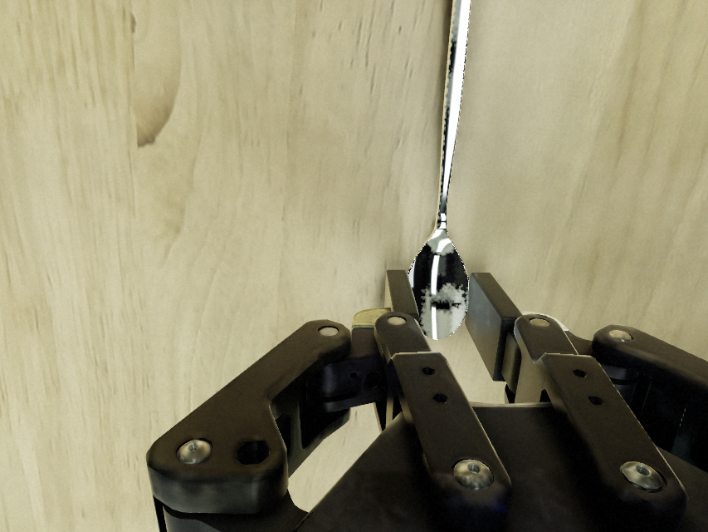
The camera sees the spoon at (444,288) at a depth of 17 centimetres.
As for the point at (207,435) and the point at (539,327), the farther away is the point at (539,327).
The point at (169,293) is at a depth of 18 centimetres.
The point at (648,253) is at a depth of 17 centimetres.
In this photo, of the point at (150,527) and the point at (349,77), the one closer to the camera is the point at (349,77).
